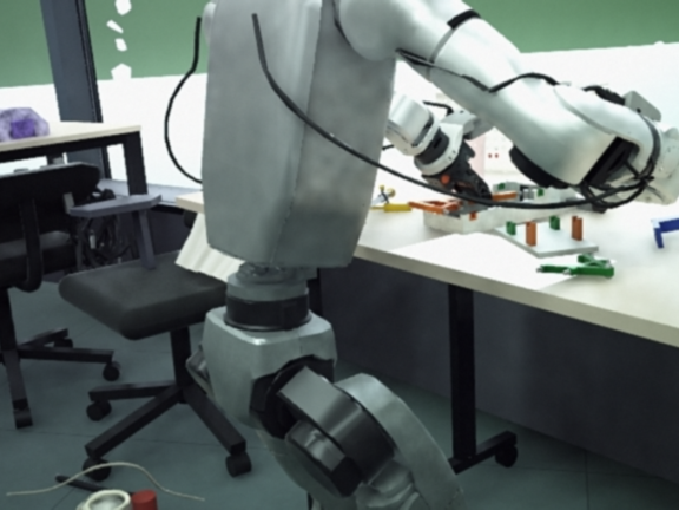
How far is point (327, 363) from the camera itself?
33.60 inches

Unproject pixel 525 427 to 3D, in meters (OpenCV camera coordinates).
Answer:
(0.487, 0.453, 2.127)

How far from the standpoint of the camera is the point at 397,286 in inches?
93.19

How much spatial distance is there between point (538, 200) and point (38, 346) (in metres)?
1.977

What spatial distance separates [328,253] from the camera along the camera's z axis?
0.804 meters

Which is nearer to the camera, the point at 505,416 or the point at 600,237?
the point at 600,237

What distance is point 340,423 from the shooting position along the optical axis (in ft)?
2.536

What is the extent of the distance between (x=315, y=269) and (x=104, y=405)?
5.488 ft

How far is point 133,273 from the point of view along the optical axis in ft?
7.053

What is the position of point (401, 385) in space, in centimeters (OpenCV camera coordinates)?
(18.5, 39.0, 243.3)

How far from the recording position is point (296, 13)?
0.717m

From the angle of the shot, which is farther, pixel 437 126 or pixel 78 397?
pixel 78 397

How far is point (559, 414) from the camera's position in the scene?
2.026 meters

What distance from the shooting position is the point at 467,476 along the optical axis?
1.916 metres

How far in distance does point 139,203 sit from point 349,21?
152.1 centimetres

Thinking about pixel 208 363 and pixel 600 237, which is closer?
pixel 208 363

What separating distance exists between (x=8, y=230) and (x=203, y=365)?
1554 millimetres

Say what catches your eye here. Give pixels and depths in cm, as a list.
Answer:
- short lever (591, 265): 82.2 cm
- platform (536, 239): 94.3 cm
